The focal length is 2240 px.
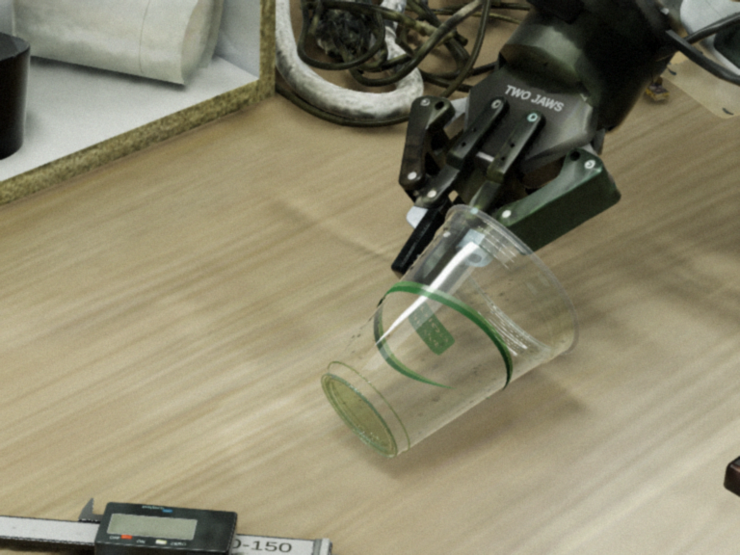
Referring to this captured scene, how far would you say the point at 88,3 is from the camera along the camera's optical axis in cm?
133.4

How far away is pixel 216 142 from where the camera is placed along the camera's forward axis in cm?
134.1

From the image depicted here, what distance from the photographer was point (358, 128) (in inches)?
53.56

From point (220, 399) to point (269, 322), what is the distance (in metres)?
0.07

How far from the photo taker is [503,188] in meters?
1.11

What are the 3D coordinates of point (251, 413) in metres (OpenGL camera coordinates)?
(-0.059, -0.068, -1.112)

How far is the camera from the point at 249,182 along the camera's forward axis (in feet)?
4.27

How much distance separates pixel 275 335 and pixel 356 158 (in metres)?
0.19

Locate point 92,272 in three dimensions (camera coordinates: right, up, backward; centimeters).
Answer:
(-15.1, 0.3, -121.6)

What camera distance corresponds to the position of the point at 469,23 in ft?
4.87

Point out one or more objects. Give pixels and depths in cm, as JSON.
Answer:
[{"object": "clear plastic cup", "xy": [423, 357], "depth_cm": 105.4}]

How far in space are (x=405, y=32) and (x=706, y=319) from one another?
346 millimetres

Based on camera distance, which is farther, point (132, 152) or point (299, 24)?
point (299, 24)

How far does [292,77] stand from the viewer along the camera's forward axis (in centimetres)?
138.7

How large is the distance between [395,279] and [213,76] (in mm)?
228

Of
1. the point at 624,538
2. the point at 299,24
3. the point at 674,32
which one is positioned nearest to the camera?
the point at 624,538

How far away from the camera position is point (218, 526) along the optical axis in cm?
101.5

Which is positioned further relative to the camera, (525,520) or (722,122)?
(722,122)
